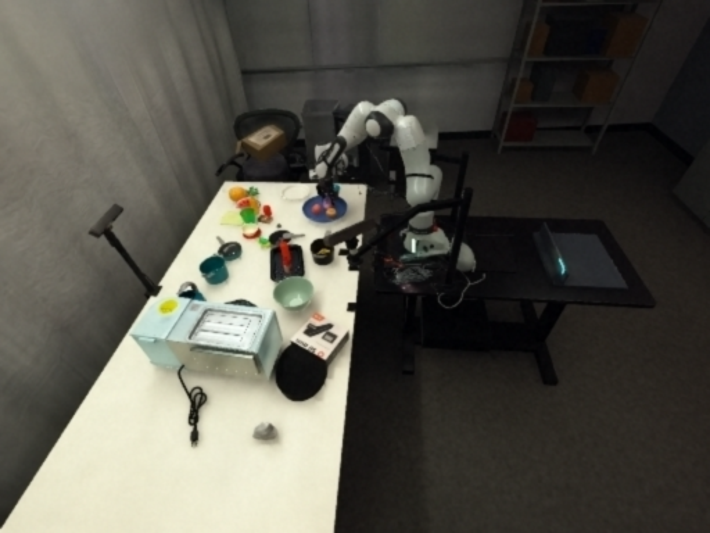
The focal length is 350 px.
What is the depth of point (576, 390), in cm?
200.5
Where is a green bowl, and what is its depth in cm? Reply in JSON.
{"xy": [301, 288], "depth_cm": 152.7}
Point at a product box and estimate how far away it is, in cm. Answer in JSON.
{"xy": [308, 357], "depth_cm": 126.8}
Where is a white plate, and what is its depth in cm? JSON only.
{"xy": [302, 189], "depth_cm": 216.4}
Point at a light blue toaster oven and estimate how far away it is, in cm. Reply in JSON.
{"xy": [175, 351], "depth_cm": 120.2}
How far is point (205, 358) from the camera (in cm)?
117.0
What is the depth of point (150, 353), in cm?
124.4
